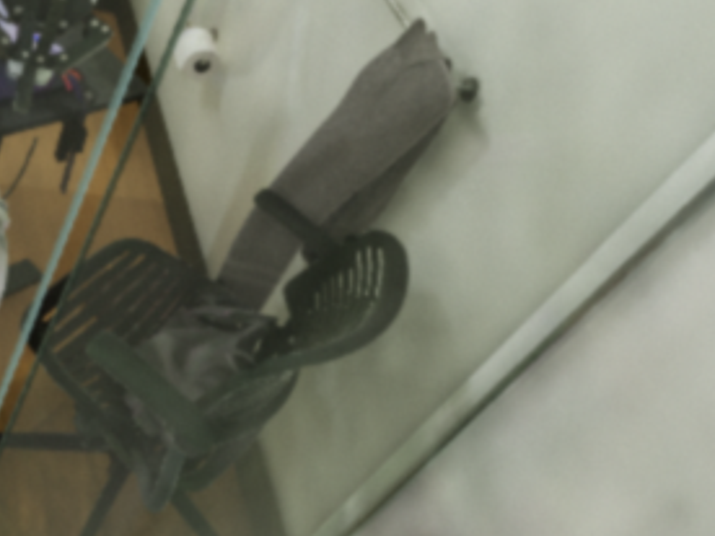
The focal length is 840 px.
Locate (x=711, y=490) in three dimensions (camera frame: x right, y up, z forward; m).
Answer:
(0.427, -0.269, 1.072)

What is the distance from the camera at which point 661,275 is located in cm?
113.9

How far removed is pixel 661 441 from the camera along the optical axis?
1.13 m

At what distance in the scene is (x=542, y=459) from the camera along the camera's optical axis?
1289 millimetres

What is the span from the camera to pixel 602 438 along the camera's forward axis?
47.41 inches

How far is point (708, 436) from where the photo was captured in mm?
1078

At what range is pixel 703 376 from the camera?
3.564 feet

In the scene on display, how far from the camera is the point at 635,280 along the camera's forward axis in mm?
1171

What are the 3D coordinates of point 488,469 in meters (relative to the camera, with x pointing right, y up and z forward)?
(0.206, -0.321, 1.379)

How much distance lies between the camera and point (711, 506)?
107.1 centimetres

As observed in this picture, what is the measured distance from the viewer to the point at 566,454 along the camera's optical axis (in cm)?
125.4
